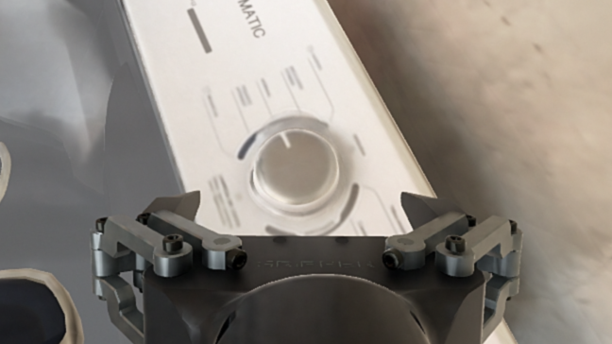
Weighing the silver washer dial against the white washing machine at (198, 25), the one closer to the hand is the silver washer dial.
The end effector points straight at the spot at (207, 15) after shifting 8 cm left and 11 cm up.
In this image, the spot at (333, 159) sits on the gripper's right.
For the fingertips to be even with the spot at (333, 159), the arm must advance 7 cm.
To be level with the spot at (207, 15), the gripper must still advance 15 cm.
